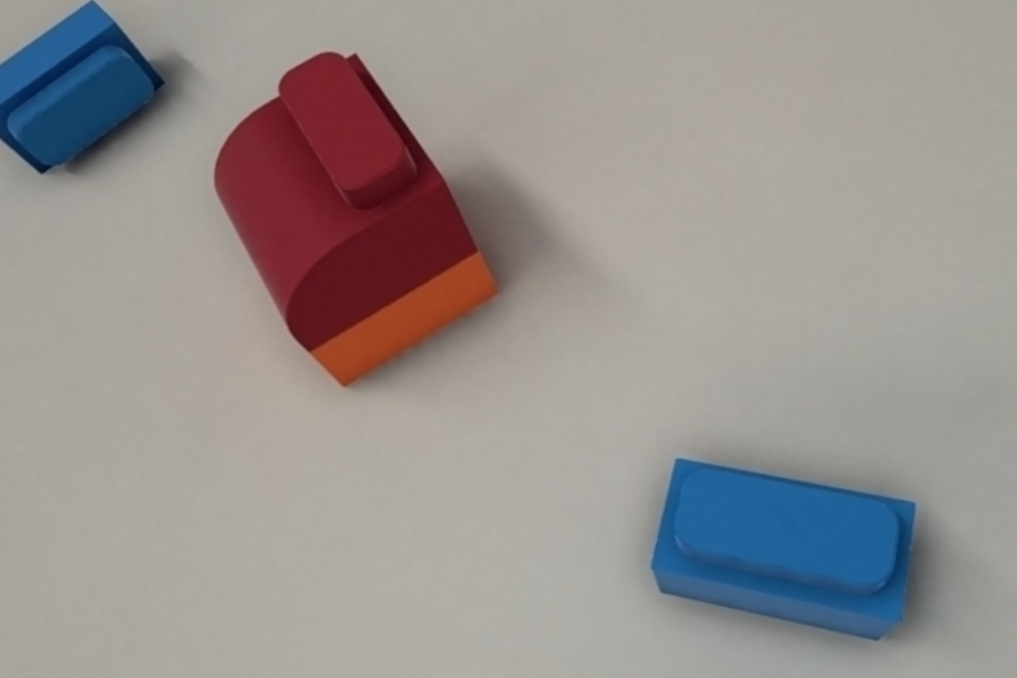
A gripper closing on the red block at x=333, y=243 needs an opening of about 3.1 cm.
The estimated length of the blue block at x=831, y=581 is 3.1 cm.
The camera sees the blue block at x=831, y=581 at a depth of 9.7 cm.
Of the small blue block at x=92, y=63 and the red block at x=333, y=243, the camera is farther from the small blue block.
